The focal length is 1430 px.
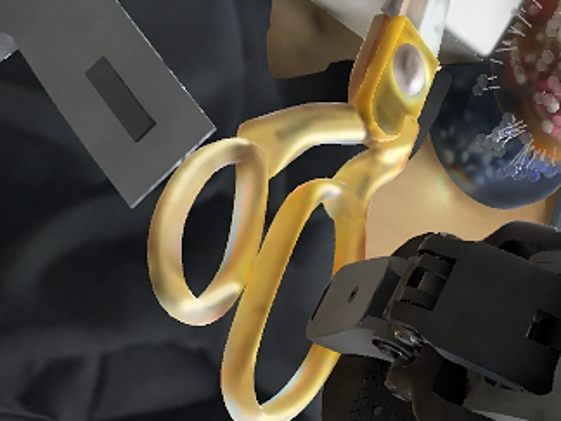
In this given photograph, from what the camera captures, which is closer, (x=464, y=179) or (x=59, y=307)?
(x=59, y=307)

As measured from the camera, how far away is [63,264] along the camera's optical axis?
435mm

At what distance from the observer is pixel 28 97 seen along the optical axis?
442 millimetres

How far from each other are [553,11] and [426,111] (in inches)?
2.62

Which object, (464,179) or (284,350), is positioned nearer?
(284,350)

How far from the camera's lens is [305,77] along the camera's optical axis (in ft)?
1.73

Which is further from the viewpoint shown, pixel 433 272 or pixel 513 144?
pixel 513 144

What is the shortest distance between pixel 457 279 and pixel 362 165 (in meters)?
0.09

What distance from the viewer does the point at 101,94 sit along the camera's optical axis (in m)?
0.13

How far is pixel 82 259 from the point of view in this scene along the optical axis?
0.44 meters

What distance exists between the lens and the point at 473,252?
0.29 metres

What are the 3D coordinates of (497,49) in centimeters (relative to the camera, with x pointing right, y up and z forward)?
(7.9, 5.9, 52.1)

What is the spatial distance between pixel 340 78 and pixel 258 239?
18.3cm

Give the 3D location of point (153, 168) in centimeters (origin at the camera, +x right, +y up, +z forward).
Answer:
(-1.1, 0.4, 12.7)

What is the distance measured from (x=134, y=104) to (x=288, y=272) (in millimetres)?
348

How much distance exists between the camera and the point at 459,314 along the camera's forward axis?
11.16 inches

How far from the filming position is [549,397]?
0.27m
